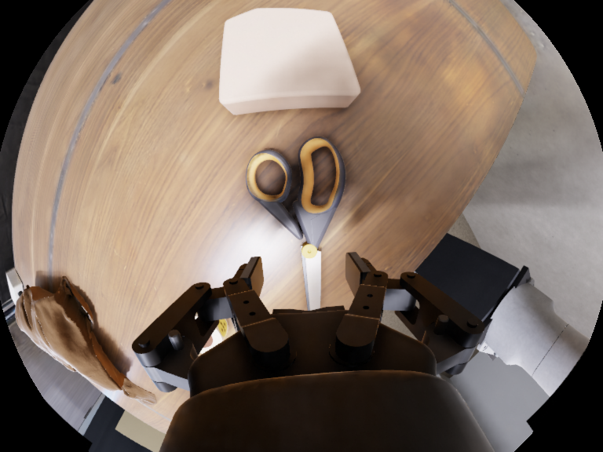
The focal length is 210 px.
Q1. How far away from the viewer does the crumpled brown cloth at [84, 323] sit?
A1. approximately 21.5 cm

Q2. Looking at this photo, what's the depth of the light pink beige block at [298, 71]?
A2. approximately 13.5 cm

Q3. Taking the point at [425, 281] as the closer one, how much farther is the point at [140, 140]?
A3. approximately 7.8 cm

Q4. Which is nearer in depth, the point at [254, 261] or the point at [369, 114]?
A4. the point at [254, 261]

Q5. Does the camera see the point at [190, 344] from a shorter distance than the point at [396, 114]?
A5. yep

Q6. Find the distance between the point at [483, 168] and the camera.
A6. approximately 19.8 cm

Q7. What is the distance between the point at [425, 281] and the light pink beige block at [298, 71], measured point to point?
A7. approximately 16.7 cm

Q8. How far off is the point at [140, 140] from the crumpled brown cloth at [84, 323]?
A8. approximately 35.4 cm

